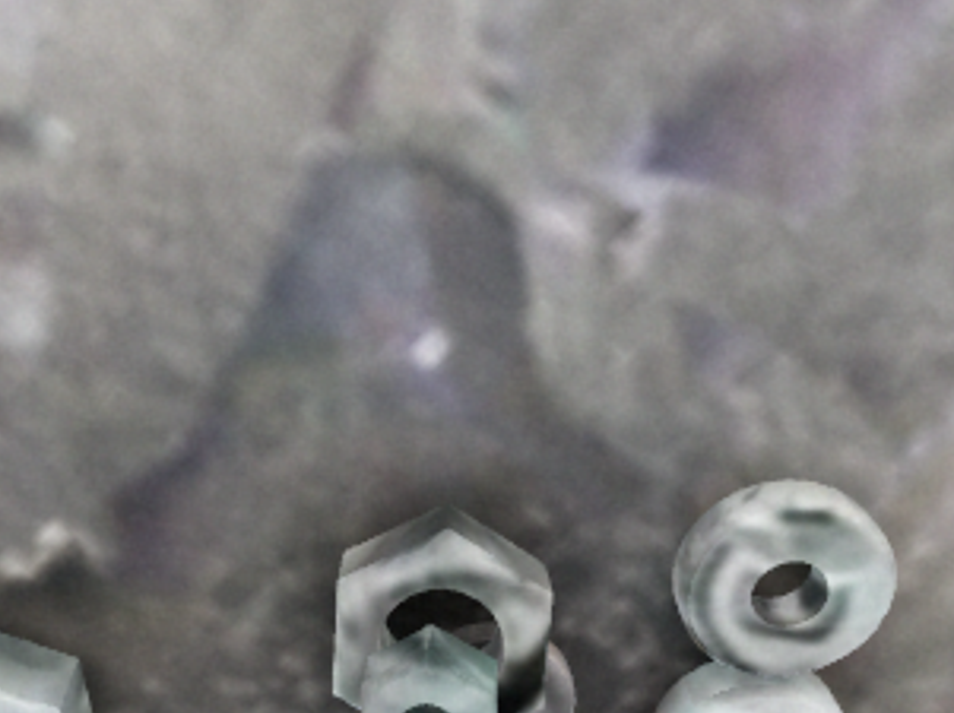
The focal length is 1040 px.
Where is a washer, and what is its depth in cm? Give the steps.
Position in the image: (708, 549)
Edge pixels: (685, 627), (880, 529)
Size in pixels = √((880 − 685)² + (627 − 529)²) = 218 px
Real size ≈ 2.3 cm
Depth = focal length × real size ÷ size in pixels = 1040 × 2.3 ÷ 218 = 11.0 cm
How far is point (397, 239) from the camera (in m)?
0.102
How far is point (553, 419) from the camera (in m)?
0.109
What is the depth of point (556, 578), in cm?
11.7
